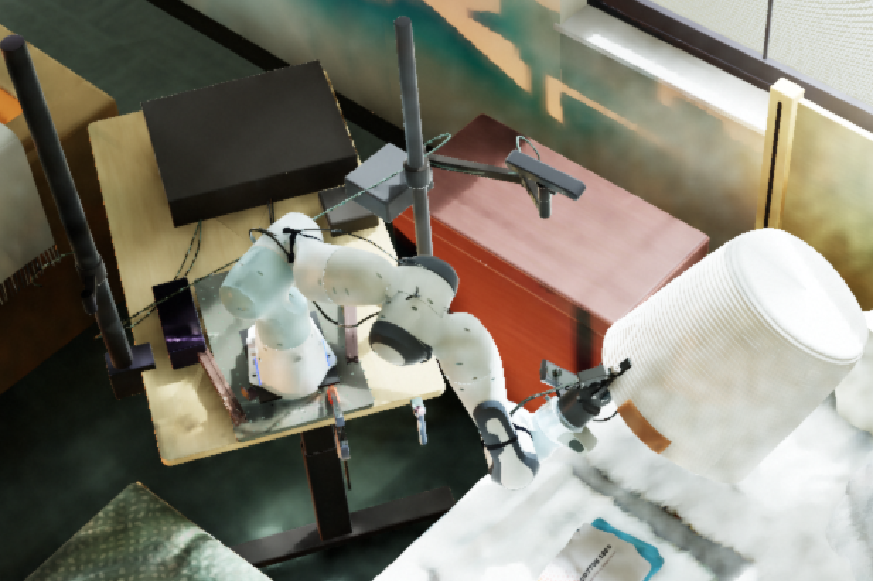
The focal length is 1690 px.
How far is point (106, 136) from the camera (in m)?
4.078
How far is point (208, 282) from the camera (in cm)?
371.8
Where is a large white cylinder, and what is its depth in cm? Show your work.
Location: (727, 368)
Edge pixels: (640, 439), (823, 257)
Apparent size = √((823 - 640)² + (439 - 257)²) = 258 px
True size ≈ 52.0 cm
Depth = focal length · true size / apparent size = 1690 · 52.0 / 258 = 340.6 cm
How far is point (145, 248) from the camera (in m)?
3.819
